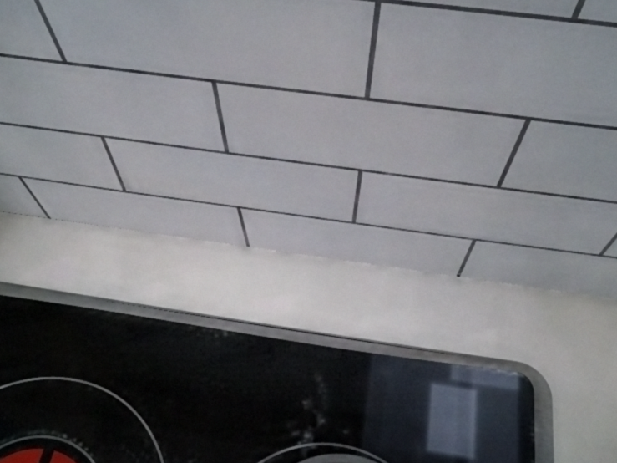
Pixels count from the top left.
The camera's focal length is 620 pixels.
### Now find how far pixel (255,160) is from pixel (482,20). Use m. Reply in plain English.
The 3D distance between pixel (482,20) and pixel (255,160) comes to 0.100 m.

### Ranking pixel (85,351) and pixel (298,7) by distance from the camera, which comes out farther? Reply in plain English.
Between pixel (85,351) and pixel (298,7), the object deeper in the scene is pixel (85,351).

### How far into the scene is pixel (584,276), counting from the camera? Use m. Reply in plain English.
From the lens, pixel (584,276) is about 0.264 m away.

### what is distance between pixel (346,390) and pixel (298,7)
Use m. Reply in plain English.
Measured in 3D, the distance from pixel (346,390) to pixel (298,7) is 0.154 m.

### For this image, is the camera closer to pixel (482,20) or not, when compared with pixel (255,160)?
Yes

